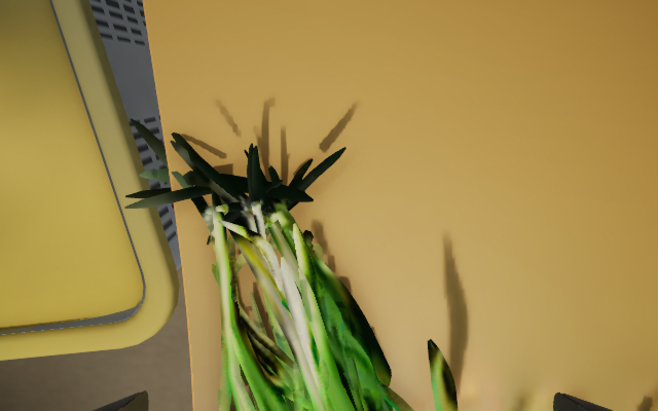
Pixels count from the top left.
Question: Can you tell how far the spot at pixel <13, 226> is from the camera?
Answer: 61.0 centimetres

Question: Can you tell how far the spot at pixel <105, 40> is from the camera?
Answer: 65.0 centimetres

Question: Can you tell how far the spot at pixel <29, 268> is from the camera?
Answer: 61.5 centimetres

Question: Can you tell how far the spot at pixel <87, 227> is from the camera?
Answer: 60.4 centimetres

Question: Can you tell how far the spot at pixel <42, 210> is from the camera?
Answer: 60.4 centimetres

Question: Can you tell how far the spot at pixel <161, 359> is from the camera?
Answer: 101.2 centimetres

